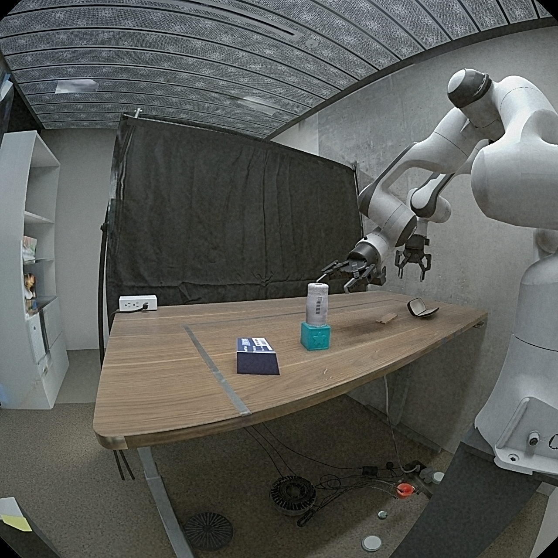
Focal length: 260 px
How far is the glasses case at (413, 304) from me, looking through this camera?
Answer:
0.985 m.
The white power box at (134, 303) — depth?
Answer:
0.820 m.
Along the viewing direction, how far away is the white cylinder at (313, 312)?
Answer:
0.583 m.
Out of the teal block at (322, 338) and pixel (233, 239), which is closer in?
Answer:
The teal block at (322, 338).
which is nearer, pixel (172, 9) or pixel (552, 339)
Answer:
Pixel (552, 339).
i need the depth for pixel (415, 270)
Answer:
1.393 m.
